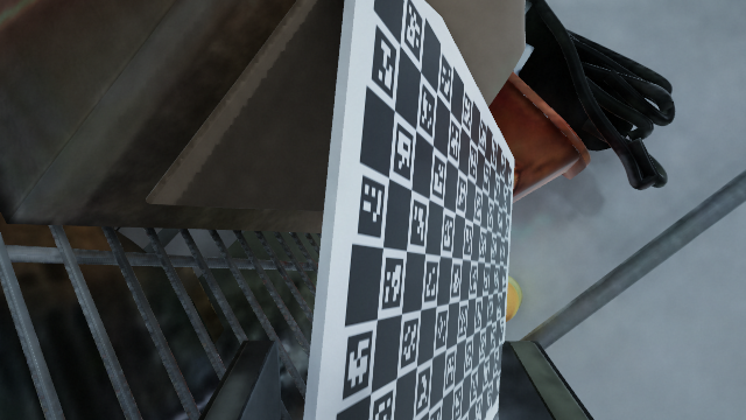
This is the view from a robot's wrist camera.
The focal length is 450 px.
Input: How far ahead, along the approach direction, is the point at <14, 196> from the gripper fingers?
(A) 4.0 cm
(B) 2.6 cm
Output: (A) 4.0 cm
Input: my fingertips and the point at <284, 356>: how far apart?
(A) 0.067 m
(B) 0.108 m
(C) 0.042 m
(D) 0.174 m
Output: (B) 0.108 m
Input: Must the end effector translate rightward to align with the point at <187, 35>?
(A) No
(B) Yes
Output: (A) No
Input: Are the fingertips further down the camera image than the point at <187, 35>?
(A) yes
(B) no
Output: (A) yes
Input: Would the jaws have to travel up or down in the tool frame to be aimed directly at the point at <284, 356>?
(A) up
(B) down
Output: (B) down
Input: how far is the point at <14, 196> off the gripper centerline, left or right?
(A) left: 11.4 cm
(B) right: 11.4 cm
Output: (A) left: 11.4 cm
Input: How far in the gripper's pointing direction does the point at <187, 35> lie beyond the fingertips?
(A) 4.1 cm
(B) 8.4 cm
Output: (A) 4.1 cm
